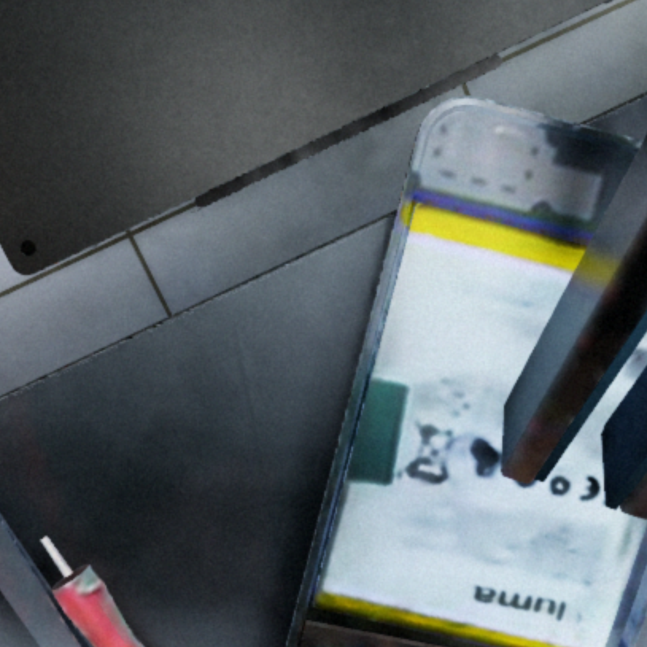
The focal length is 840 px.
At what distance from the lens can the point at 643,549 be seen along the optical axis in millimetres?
173

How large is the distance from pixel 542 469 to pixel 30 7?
24.22 inches

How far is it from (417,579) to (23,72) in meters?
0.59

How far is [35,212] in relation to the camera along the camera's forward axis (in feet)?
2.19

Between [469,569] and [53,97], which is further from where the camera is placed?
[53,97]

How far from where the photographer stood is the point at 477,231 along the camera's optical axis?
161mm

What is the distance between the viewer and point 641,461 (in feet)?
0.47

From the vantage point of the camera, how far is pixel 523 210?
0.16 meters

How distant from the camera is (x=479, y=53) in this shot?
0.64m

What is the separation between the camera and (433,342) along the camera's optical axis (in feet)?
0.54

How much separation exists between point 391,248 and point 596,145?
1.73 inches

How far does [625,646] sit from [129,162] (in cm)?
56.4

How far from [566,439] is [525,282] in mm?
34

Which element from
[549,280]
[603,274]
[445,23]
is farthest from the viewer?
[445,23]

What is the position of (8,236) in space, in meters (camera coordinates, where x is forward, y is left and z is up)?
(0.672, 0.245, 0.067)

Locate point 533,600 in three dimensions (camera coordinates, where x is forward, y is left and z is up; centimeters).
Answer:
(17.2, -4.4, -5.8)

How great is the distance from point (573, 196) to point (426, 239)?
0.098 feet

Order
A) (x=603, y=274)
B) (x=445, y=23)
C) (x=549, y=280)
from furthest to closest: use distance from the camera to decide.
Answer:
(x=445, y=23) > (x=549, y=280) > (x=603, y=274)

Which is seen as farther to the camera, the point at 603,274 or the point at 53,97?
the point at 53,97

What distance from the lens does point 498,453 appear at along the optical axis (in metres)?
0.17

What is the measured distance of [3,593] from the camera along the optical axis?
180mm

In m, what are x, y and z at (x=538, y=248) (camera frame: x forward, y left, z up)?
(0.161, -0.041, 0.014)

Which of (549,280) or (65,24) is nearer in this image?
(549,280)
